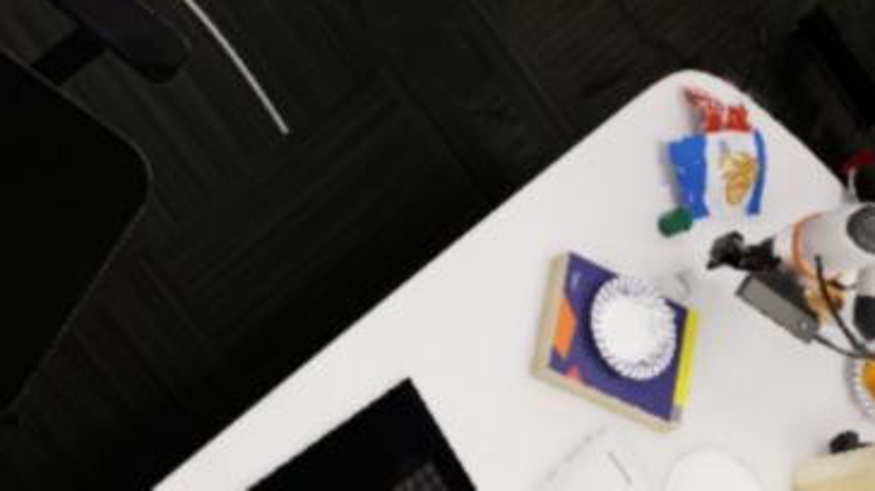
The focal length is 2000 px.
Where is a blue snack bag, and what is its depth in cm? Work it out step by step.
Position in the image: (731, 167)
Endpoints: (715, 132), (722, 216)
Apparent size = sqrt((722 - 715)**2 + (216 - 132)**2) = 84 px
Actual size ~ 13.0 cm
Distance = focal length * actual size / apparent size = 2000 * 13.0 / 84 = 309.5 cm
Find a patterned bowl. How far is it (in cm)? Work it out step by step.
Position in the image: (647, 345)
Endpoints: (633, 277), (633, 377)
Apparent size = 377 - 277 = 100 px
Actual size ~ 14.5 cm
Distance = focal length * actual size / apparent size = 2000 * 14.5 / 100 = 290.0 cm
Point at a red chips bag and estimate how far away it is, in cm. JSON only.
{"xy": [715, 119], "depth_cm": 309.2}
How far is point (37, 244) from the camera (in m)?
2.728
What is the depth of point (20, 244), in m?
2.713
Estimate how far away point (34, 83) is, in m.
2.796
